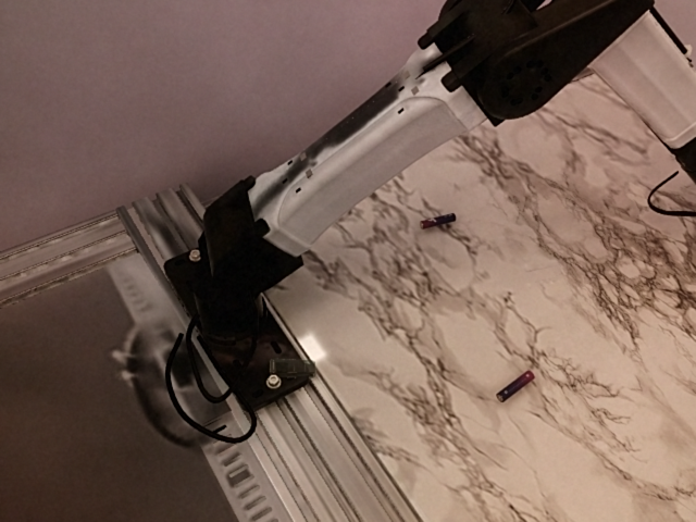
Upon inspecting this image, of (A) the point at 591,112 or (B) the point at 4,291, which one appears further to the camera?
(A) the point at 591,112

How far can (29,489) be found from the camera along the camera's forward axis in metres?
0.537

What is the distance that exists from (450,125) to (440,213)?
0.290 m

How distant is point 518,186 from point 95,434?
55.3 centimetres

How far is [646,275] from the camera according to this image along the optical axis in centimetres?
71.5

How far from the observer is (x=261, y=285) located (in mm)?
549

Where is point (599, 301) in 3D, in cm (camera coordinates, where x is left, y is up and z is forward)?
(-27.0, -4.4, 68.9)

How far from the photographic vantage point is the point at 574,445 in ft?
1.907

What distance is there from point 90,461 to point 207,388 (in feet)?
0.379

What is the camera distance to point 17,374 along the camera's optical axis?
60.5 centimetres

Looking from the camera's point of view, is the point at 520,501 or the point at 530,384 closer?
the point at 520,501

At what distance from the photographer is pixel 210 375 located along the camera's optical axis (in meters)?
0.613

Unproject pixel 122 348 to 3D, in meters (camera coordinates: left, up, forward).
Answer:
(0.221, -0.086, 0.628)

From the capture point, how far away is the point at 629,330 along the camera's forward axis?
2.185ft

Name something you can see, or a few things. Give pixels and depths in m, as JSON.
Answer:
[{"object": "purple battery", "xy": [501, 398], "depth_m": 0.600}]

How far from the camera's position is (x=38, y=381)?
602mm

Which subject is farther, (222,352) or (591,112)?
(591,112)

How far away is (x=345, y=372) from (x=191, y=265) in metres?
0.200
